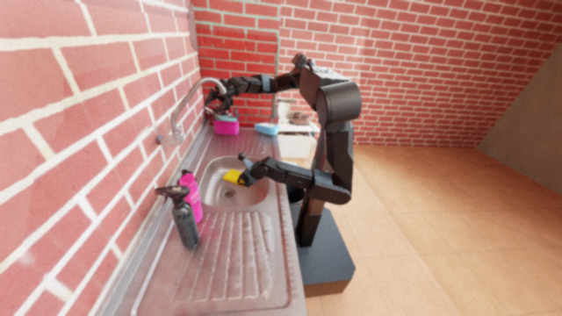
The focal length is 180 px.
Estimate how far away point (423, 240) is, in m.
1.734
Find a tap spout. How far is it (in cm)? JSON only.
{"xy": [182, 105], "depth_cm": 65.2}
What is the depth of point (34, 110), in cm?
31.0
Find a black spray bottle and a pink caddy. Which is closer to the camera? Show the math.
Black spray bottle: at (181, 217), depth ~ 55.0 cm
Pink caddy: at (219, 130), depth ~ 131.0 cm
Depths: 55.0 < 131.0
Answer: black spray bottle
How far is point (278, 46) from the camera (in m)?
1.190
